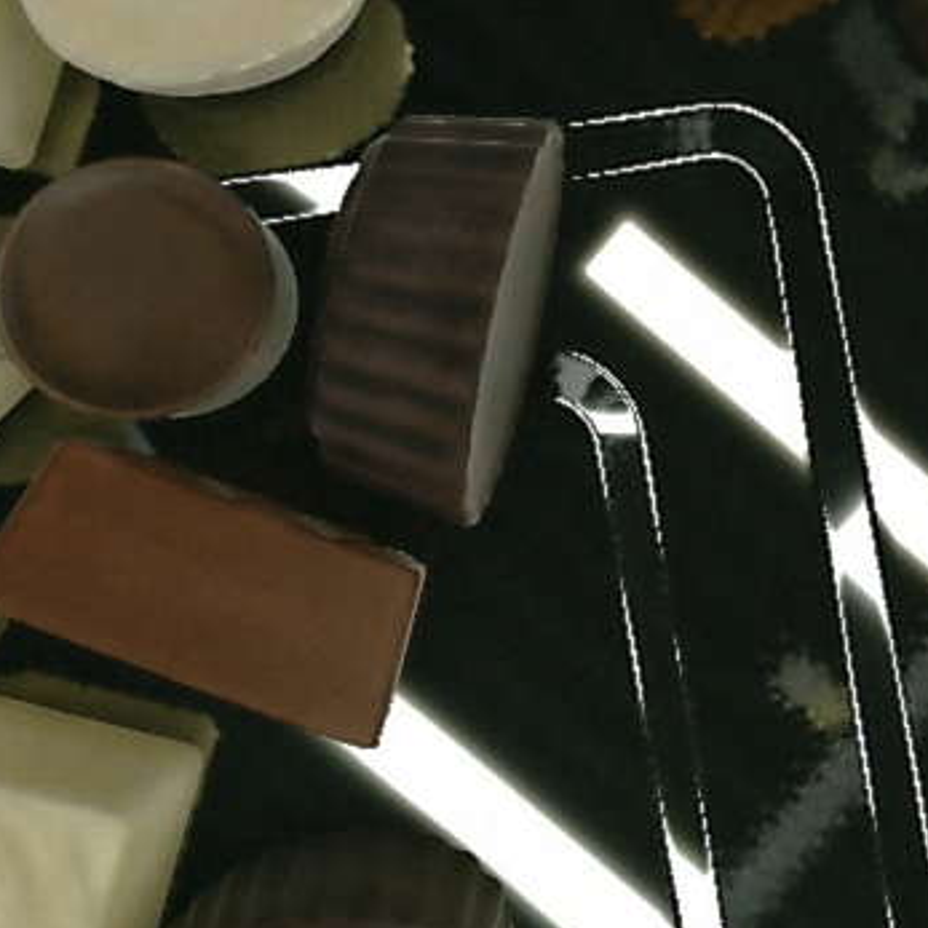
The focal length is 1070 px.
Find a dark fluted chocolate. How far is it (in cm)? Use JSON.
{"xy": [413, 410], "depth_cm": 8.7}
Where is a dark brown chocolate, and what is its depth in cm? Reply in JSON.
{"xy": [110, 300], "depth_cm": 9.1}
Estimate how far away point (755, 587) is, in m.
0.11
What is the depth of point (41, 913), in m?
0.09
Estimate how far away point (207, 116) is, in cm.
10.8
